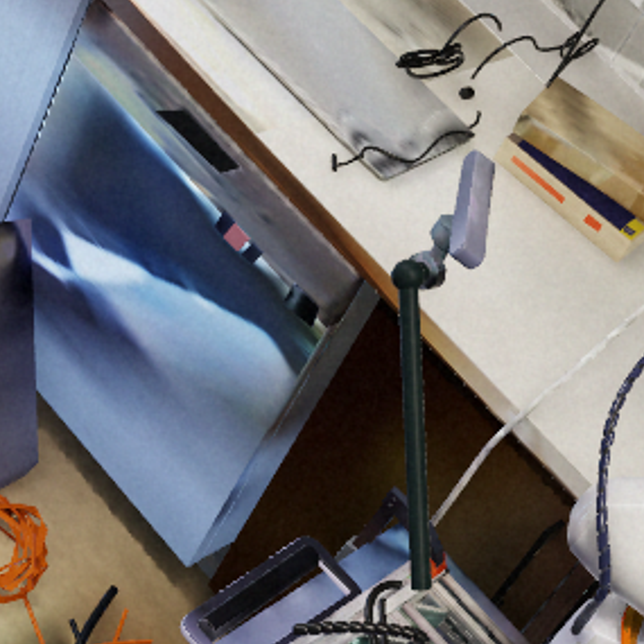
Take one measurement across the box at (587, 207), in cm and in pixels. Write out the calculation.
Real size: about 25.6 cm
Opposite edges: (504, 138), (636, 248)
Size in pixels = sqrt((636 - 504)^2 + (248 - 138)^2) = 172 px
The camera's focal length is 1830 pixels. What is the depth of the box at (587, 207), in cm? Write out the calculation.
Distance = focal length * real size / size in pixels = 1830 * 25.6 / 172 = 272.4 cm
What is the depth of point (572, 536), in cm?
186.5
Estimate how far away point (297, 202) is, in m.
2.518
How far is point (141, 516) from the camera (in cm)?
310.2
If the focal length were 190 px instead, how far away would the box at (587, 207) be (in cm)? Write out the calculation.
Distance = focal length * real size / size in pixels = 190 * 25.6 / 172 = 28.3 cm
